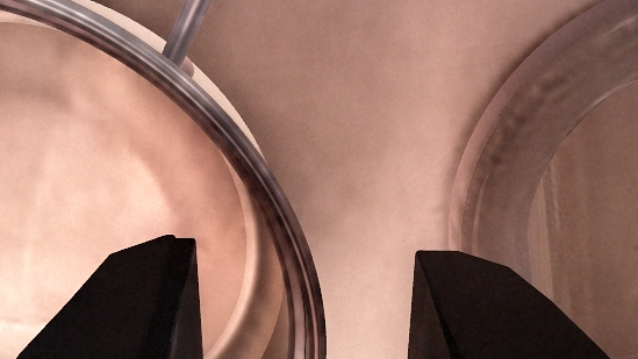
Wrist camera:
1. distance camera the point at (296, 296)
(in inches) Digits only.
4
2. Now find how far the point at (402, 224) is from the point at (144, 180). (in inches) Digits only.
2
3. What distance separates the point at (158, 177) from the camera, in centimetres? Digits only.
12
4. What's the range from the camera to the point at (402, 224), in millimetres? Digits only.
130
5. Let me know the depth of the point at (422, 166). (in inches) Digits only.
5
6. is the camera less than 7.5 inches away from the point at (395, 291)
Yes
